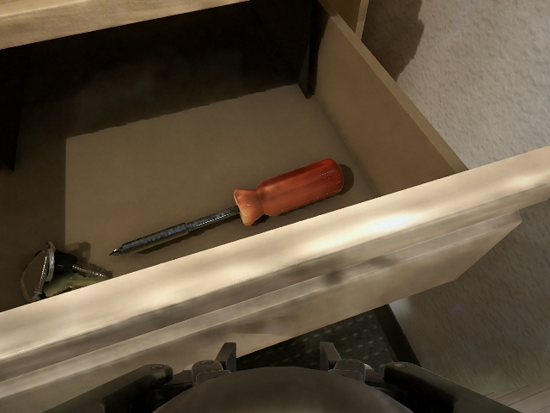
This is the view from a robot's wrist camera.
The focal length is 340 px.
1. Between the red screwdriver near (295, 188) and the keys near (57, 281), how far is it?
19.1 cm
2. Is the distance from the camera to the point at (447, 14) greater than the distance to the keys near (57, 281)?
yes
3. The red screwdriver near (295, 188) is less than 50 cm from camera, true?
yes
4. Find out if the point at (421, 352) is farther than 30 cm from the camera
yes
5. So which is further, the point at (119, 37) or the point at (81, 311)?
the point at (119, 37)
6. Compare the depth of the point at (265, 236) and the point at (266, 130). Which is farther?
the point at (266, 130)
7. Find the distance between the point at (51, 136) and the camera.
34.6 cm
8. Not the pixel distance, the real one: how far is the point at (266, 130) from the point at (119, 37)?
25.9 cm
